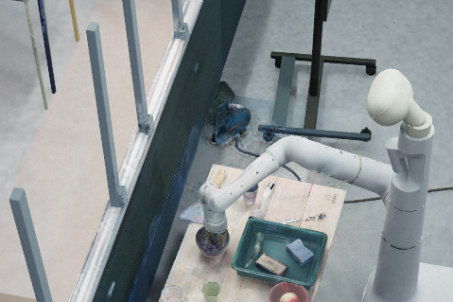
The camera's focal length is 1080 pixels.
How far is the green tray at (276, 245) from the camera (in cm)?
435.8
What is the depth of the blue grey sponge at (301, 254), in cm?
443.6
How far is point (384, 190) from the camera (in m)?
4.157
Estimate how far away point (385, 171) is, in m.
4.133
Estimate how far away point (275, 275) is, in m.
4.349
